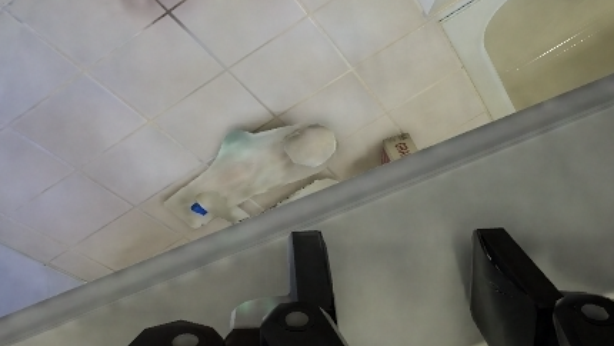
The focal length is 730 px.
Sideways move to line up with the surface at (272, 242), please. Measure in inches. Roughly is fine. Number only. Count right as positive.

-1

how much further forward from fingertips to the surface at (272, 242)
Measure in inches. Roughly is fine. Number only.

1

